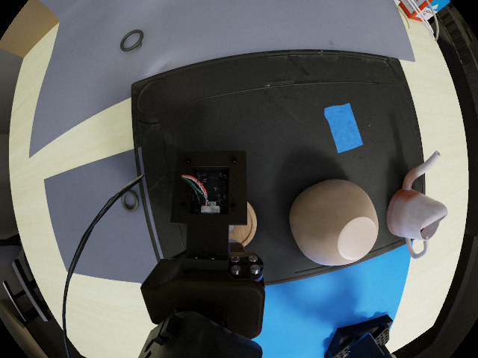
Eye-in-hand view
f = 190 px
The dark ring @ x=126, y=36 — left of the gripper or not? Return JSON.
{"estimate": true}
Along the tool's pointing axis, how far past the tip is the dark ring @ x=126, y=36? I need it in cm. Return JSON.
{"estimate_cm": 3.0}
